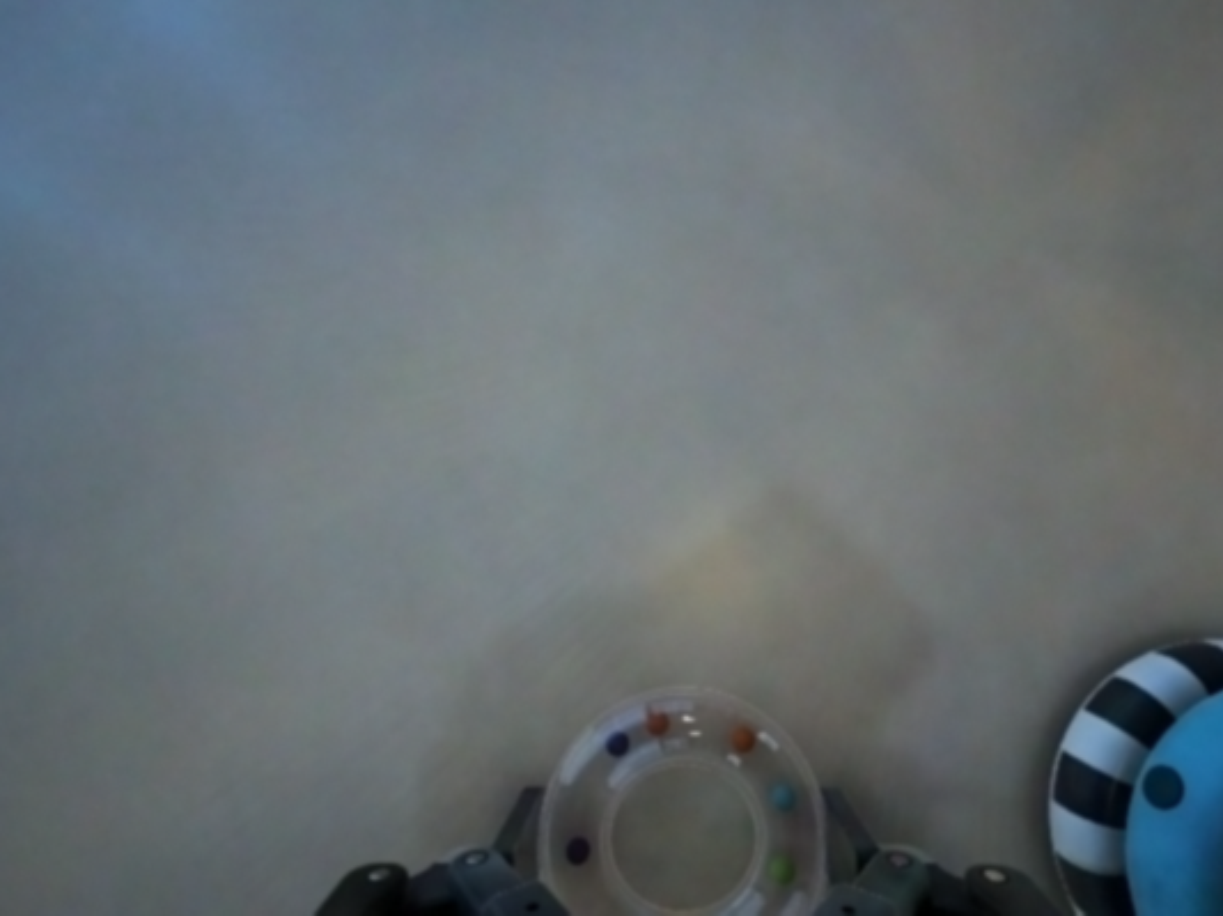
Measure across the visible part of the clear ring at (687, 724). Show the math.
Real size: about 7.8 cm
Edges: (543, 801), (823, 801)
Size in the image = 823 - 543 = 280 px
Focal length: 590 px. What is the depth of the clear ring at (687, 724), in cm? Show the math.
Depth = focal length * real size / size in the image = 590 * 7.8 / 280 = 16.4 cm
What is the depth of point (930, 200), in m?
0.20
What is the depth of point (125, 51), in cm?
21.3
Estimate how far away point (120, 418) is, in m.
0.20
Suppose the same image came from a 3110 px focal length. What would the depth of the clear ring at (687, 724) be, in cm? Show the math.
Depth = focal length * real size / size in the image = 3110 * 7.8 / 280 = 86.6 cm
